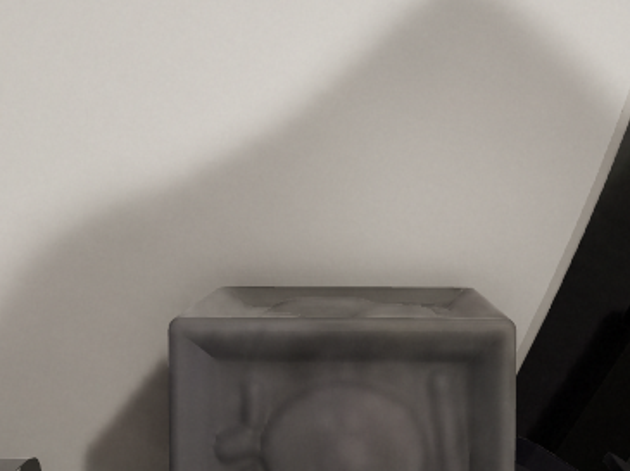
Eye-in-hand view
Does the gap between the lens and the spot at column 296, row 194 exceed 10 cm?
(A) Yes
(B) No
(A) Yes

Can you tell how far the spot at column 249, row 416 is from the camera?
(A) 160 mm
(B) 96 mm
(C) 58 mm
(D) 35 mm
(A) 160 mm

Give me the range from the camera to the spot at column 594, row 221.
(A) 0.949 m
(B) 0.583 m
(A) 0.949 m

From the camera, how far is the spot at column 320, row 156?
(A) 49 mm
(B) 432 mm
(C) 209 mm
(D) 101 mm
(C) 209 mm

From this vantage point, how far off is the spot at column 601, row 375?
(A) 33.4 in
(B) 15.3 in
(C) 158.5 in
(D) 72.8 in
(A) 33.4 in

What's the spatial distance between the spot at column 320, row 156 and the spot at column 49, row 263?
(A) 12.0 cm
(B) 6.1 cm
(B) 6.1 cm

